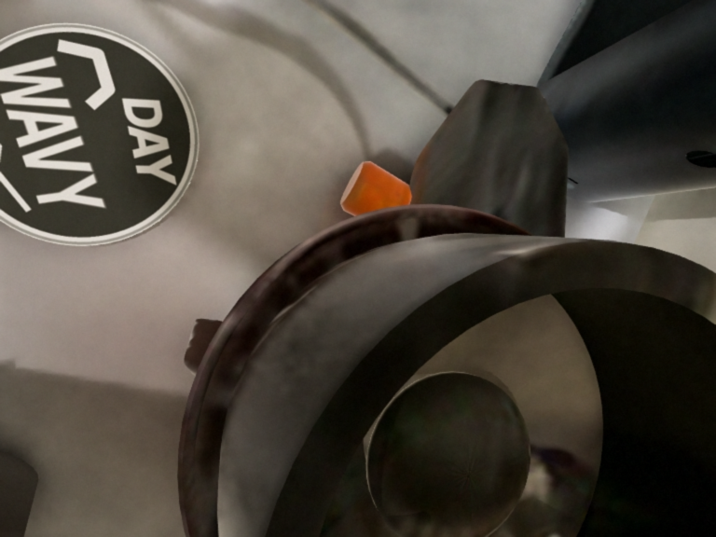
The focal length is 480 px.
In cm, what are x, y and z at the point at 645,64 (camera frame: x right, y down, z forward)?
(8.4, -5.9, 13.8)

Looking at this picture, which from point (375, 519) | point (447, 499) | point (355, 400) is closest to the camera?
point (355, 400)

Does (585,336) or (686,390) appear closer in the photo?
(686,390)

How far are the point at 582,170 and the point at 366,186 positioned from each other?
0.087 meters

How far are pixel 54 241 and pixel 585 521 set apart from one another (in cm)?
19.0

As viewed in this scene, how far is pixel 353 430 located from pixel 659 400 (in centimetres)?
10.1

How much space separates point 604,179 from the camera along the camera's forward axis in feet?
0.601

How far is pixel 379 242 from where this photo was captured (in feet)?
0.421

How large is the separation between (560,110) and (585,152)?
1.8 centimetres

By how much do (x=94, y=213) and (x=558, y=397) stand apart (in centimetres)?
16.2

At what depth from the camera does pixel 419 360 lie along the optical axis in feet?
0.210

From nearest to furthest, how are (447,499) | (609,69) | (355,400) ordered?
(355,400) → (447,499) → (609,69)

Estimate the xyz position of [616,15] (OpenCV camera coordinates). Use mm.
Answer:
(119, -116, 219)

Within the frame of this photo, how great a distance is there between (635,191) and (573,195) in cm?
3.1

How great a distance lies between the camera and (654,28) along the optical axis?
0.465 feet

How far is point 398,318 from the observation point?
0.210 feet

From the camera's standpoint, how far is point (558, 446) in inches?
5.70

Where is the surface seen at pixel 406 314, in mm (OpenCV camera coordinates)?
(6, 6, 64)

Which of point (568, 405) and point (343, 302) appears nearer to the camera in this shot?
point (343, 302)

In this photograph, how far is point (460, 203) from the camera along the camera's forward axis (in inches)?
6.86

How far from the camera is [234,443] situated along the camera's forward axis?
0.288 ft

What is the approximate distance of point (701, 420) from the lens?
11.1 centimetres

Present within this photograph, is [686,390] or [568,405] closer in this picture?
[686,390]
